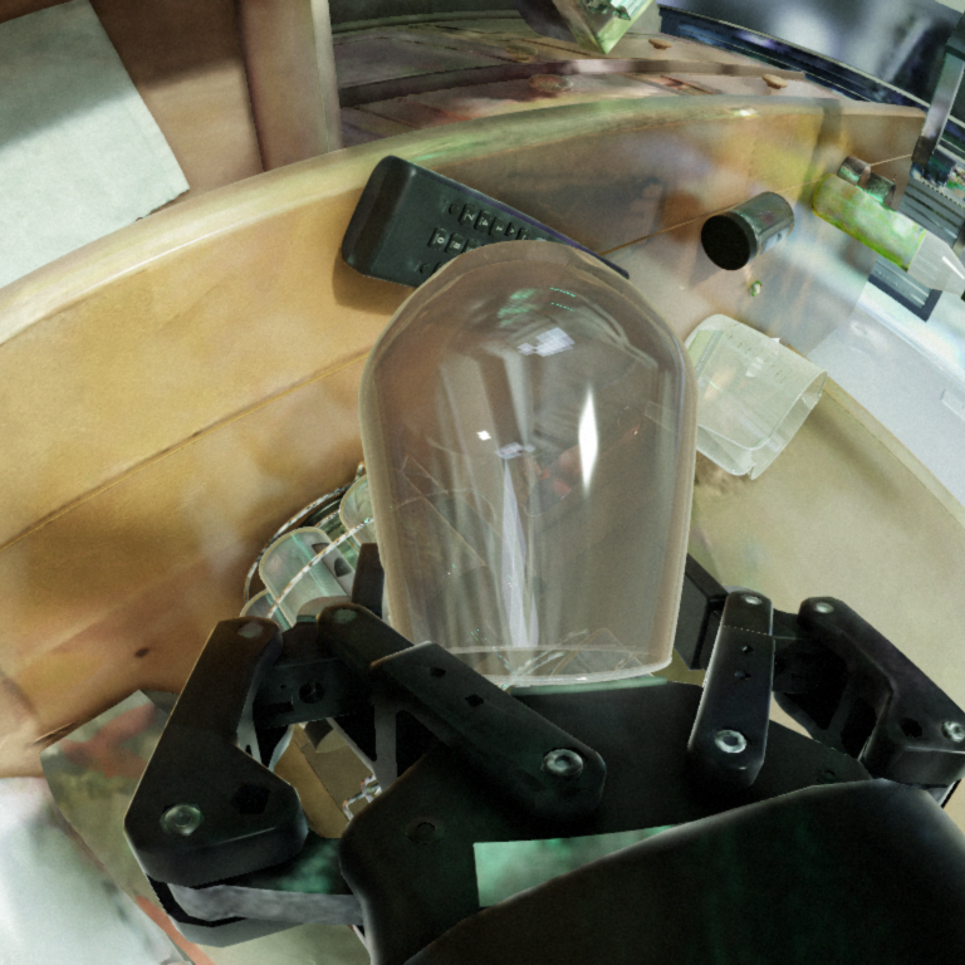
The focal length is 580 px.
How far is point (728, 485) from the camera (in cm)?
60.1
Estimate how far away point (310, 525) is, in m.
0.319
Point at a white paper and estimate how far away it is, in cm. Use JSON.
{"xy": [50, 88], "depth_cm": 26.1}
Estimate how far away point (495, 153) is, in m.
0.230
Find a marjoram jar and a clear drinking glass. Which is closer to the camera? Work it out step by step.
Marjoram jar: pixel (736, 228), depth ≈ 35.0 cm
Clear drinking glass: pixel (519, 503), depth ≈ 11.1 cm
Compare the depths: 11.1 < 35.0
Answer: clear drinking glass
